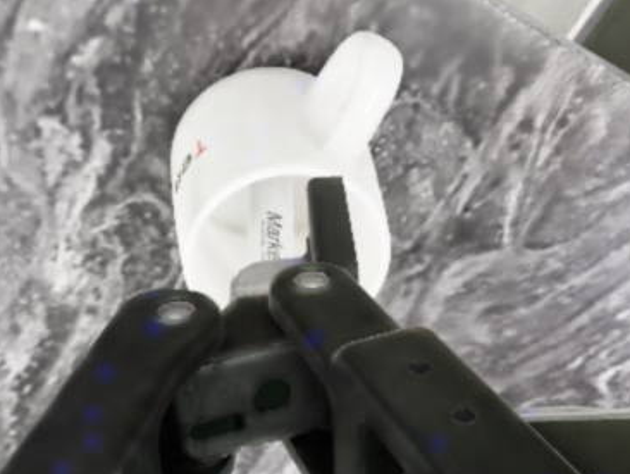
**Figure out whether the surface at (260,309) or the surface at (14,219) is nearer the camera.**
The surface at (260,309).

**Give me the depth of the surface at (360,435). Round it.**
4 inches.

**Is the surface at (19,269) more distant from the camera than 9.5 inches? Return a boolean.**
True

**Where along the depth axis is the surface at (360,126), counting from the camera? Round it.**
15 inches.

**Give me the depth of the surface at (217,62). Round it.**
18 inches.

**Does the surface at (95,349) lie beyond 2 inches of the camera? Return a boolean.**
True

